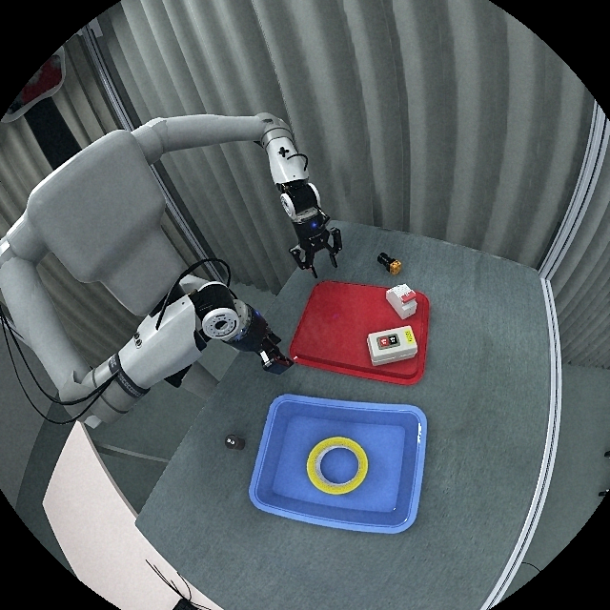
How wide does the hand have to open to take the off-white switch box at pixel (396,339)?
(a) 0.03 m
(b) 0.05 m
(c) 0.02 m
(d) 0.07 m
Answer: (d)
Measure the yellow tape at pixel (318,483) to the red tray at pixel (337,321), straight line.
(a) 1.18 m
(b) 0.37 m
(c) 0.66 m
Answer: (b)
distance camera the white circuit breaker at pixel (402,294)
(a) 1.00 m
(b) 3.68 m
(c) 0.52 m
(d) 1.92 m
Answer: (c)
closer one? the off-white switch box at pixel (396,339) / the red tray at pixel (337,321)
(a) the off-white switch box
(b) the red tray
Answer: (a)
